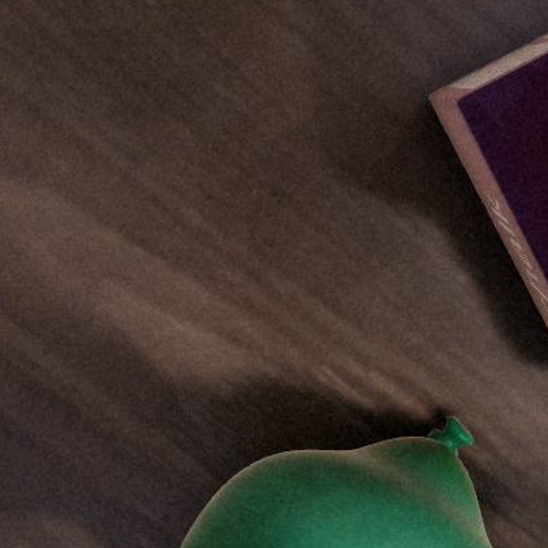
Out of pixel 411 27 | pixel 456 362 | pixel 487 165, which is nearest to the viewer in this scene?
pixel 487 165

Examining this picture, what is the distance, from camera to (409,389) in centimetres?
16.6

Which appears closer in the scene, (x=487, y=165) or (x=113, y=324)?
(x=487, y=165)

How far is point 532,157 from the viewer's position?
115mm

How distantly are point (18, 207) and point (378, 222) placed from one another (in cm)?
7.9

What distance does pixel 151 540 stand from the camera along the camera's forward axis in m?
0.18

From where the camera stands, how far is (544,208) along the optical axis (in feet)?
0.39

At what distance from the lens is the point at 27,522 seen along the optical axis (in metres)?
0.18

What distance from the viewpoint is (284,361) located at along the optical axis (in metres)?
0.17

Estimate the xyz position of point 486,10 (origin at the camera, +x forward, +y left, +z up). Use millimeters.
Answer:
(140, -43, 54)

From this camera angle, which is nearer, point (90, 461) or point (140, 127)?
point (140, 127)

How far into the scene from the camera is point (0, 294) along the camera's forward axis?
16.8 cm

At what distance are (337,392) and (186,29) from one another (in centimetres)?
8.7

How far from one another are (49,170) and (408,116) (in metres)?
0.08

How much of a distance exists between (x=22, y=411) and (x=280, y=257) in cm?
7.2

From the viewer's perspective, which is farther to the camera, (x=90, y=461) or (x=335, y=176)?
(x=90, y=461)

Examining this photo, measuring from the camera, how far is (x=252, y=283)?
0.16m

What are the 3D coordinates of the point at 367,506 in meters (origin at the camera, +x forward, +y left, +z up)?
(0.123, -0.016, -0.039)

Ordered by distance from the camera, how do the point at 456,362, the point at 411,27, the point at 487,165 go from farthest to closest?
1. the point at 456,362
2. the point at 411,27
3. the point at 487,165

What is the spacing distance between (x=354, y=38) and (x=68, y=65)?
60 mm

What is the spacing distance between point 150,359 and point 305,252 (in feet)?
0.14

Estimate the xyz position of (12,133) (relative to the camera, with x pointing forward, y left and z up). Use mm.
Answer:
(157, 55, 30)

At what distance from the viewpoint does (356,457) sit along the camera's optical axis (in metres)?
0.14
